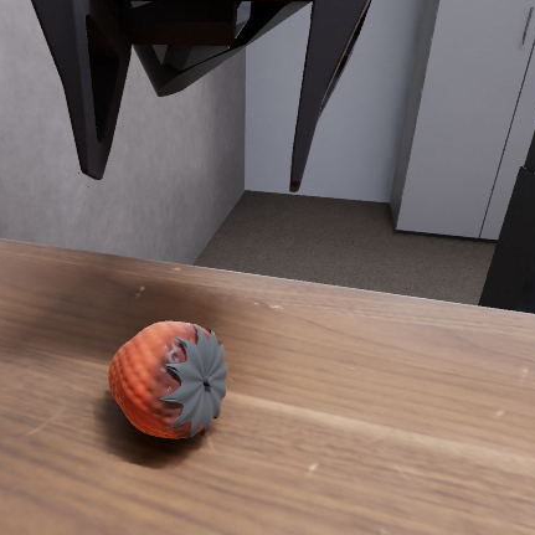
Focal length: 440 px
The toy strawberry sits 16.0 centimeters from the camera.
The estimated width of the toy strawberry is 4.8 centimeters.
